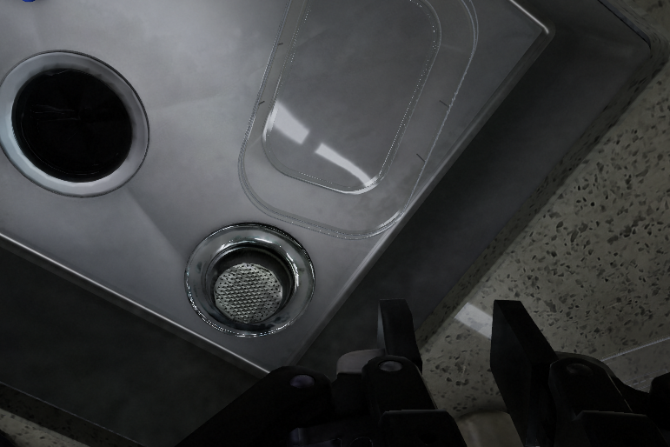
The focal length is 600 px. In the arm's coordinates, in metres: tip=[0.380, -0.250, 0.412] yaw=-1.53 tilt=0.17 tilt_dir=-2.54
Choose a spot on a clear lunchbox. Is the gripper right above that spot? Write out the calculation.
Clear lunchbox: pixel (364, 57)
Going straight down, the gripper lands at: (347, 98)
Error right in the image ≈ 0.012 m
Error up in the image ≈ 0.031 m
Image right, in the arm's axes = (cos(yaw), sin(yaw)) = (cos(-1.53), sin(-1.53)) = (0.041, -0.999)
Image up, in the arm's axes = (-sin(yaw), cos(yaw)) = (0.999, 0.041)
Move = error right × image right + error up × image up = 0.012 × (0.041, -0.999) + 0.031 × (0.999, 0.041) = (0.031, -0.011) m
Target = tip + move = (0.380, -0.250) + (0.031, -0.011) = (0.411, -0.261) m
Length of the move = √(0.031² + (-0.011)²) = 0.033 m
Lined up (within 0.02 m)? 0.033 ≥ 0.02, so no
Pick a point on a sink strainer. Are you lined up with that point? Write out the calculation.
Sink strainer: pixel (255, 286)
Going straight down, the gripper lands at: (347, 98)
Error right in the image ≈ -0.077 m
Error up in the image ≈ -0.153 m
Image right, in the arm's axes = (cos(yaw), sin(yaw)) = (cos(-1.53), sin(-1.53)) = (0.041, -0.999)
Image up, in the arm's axes = (-sin(yaw), cos(yaw)) = (0.999, 0.041)
Move = error right × image right + error up × image up = -0.077 × (0.041, -0.999) + (-0.153) × (0.999, 0.041) = (-0.156, 0.071) m
Target = tip + move = (0.380, -0.250) + (-0.156, 0.071) = (0.224, -0.179) m
Length of the move = √((-0.156)² + 0.071²) = 0.171 m
Lined up (within 0.02 m)? 0.171 ≥ 0.02, so no
